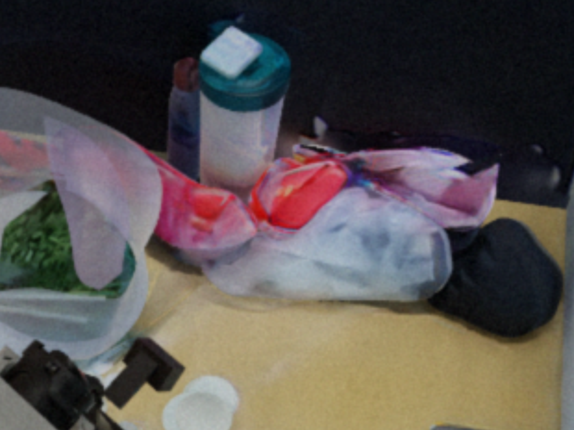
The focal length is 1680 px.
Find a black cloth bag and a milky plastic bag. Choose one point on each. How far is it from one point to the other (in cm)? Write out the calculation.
Black cloth bag: pixel (504, 275), depth ≈ 155.3 cm
Milky plastic bag: pixel (352, 230), depth ≈ 155.0 cm
Offset in the image plane ≈ 14.7 cm
Depth offset = 155.3 - 155.0 = 0.3 cm
Distance = √(offset in the image plane² + depth offset²) = √(14.7² + 0.3²) = 14.7 cm
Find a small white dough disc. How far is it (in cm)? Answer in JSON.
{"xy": [202, 416], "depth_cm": 150.6}
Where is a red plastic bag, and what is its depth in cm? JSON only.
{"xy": [221, 217], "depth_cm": 156.2}
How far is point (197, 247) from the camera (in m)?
1.565
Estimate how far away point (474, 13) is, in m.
1.465
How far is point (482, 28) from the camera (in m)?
1.477
